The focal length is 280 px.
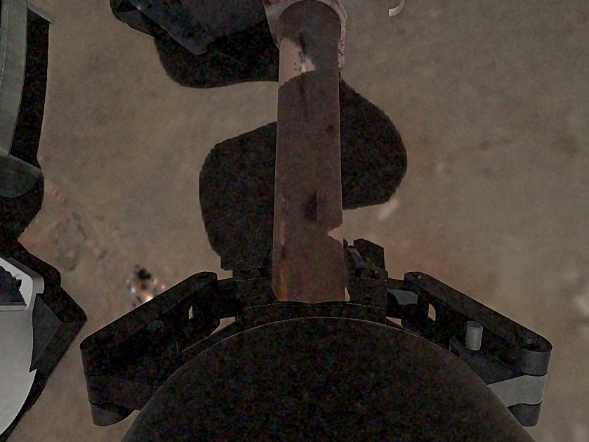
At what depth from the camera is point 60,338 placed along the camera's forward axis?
26.2 centimetres

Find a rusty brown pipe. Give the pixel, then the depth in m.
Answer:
(315,236), 0.151 m

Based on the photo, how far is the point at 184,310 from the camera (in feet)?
0.354

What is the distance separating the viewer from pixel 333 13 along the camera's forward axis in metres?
0.191

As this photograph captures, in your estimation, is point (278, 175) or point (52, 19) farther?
point (52, 19)

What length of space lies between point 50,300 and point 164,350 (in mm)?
268

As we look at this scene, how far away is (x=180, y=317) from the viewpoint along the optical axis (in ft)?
0.346

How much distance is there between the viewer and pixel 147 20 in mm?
320

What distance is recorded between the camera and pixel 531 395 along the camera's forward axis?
0.077 meters

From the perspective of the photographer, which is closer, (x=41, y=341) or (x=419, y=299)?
(x=419, y=299)

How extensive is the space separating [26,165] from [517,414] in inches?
18.49

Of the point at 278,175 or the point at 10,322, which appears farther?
the point at 10,322

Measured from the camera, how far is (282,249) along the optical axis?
156mm

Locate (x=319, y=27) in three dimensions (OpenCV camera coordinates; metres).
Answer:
(0.017, -0.129, 0.184)

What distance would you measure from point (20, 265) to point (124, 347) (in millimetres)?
305

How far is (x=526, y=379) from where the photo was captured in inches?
3.00

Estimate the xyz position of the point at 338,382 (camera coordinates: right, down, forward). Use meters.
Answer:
(0.005, 0.018, 0.032)

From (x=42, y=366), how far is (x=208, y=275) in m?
0.255
